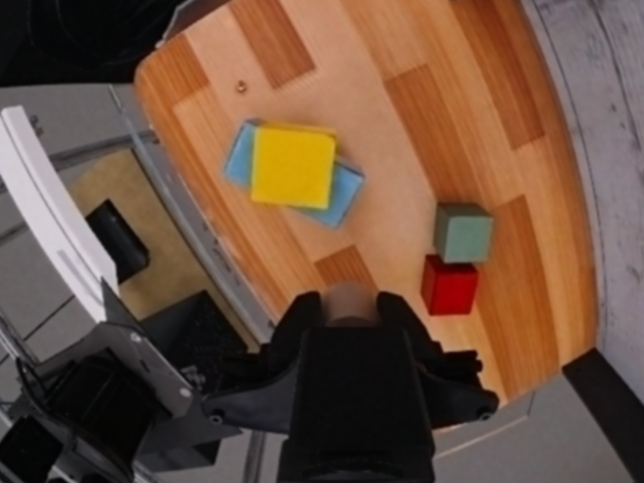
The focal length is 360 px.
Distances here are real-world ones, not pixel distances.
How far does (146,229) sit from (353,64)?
0.572 meters

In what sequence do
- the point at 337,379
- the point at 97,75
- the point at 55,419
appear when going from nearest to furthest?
the point at 337,379 < the point at 55,419 < the point at 97,75

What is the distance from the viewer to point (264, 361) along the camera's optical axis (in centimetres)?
12.6

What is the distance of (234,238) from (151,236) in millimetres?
486

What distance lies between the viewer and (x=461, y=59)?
0.185m

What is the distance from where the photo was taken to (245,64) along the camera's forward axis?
19.1 centimetres

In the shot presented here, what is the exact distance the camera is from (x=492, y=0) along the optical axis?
6.61 inches

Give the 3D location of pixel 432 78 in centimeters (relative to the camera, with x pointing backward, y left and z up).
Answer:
(-19.1, -6.5, 9.7)

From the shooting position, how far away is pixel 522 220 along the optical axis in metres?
0.222

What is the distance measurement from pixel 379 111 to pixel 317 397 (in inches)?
6.78

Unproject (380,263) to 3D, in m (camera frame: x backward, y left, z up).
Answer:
(-0.237, -0.039, -0.015)

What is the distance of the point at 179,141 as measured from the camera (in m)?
0.210

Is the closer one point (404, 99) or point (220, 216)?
point (404, 99)

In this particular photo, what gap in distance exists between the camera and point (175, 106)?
0.201 m

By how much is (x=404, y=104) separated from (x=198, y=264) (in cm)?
55.3

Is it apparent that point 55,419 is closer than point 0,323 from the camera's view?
Yes

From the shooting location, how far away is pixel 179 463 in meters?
0.452
